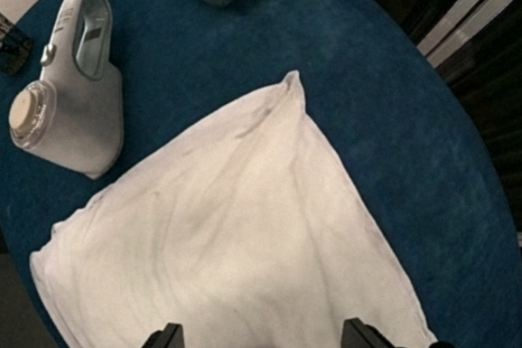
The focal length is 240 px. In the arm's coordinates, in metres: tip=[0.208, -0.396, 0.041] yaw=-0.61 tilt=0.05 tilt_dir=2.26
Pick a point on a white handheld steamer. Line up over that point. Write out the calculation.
White handheld steamer: at (81, 112)
Going straight down, the gripper lands at: (262, 284)
Offset right in the image ~ -0.148 m
Offset up in the image ~ 0.143 m
Image right, in the arm's axes = (cos(yaw), sin(yaw)) = (cos(-0.61), sin(-0.61)) = (0.820, -0.573)
Image up, in the arm's axes = (-sin(yaw), cos(yaw)) = (0.573, 0.820)
Move = offset right * image right + offset up * image up = -0.148 * (0.820, -0.573) + 0.143 * (0.573, 0.820) = (-0.039, 0.202) m
Goal = tip + move = (0.208, -0.396) + (-0.039, 0.202) = (0.169, -0.194) m
Distance to move = sqrt((-0.039)**2 + 0.202**2) = 0.206 m
Lined up before moving (within 0.02 m)? 0.206 >= 0.02, so no
